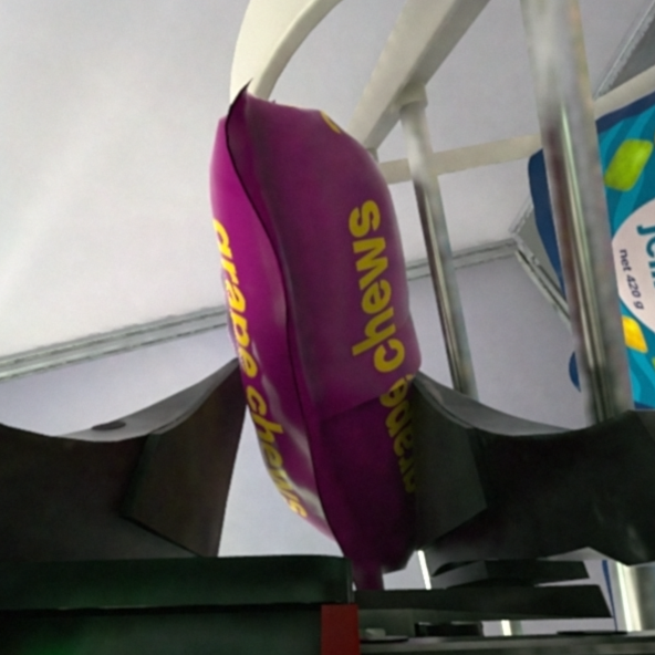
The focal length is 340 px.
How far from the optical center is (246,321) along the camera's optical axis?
0.089 metres

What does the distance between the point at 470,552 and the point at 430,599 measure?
0.016 meters

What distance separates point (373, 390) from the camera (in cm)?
9.4

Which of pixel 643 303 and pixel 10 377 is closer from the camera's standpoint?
pixel 643 303

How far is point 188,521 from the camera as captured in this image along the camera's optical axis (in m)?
0.086

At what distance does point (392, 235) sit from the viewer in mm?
100

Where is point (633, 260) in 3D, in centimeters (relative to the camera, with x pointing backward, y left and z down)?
(-16.4, -14.9, -3.3)

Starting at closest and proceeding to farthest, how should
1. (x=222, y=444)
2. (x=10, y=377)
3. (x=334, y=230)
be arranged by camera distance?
(x=334, y=230) → (x=222, y=444) → (x=10, y=377)

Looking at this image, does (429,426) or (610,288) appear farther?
(429,426)

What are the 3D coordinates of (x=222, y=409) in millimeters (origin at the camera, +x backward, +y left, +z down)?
(-113, 34, 27)

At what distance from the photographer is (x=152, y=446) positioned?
0.226ft

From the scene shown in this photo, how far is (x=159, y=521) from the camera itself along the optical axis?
0.233ft

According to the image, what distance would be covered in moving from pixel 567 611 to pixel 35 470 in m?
0.090

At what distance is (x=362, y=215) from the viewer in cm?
8.8

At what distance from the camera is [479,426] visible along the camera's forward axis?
70mm

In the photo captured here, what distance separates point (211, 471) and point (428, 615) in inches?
2.63

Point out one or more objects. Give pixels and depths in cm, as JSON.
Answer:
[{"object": "purple candy bag", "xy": [313, 398], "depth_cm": 8.3}]

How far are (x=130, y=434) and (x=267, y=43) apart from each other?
0.091 meters
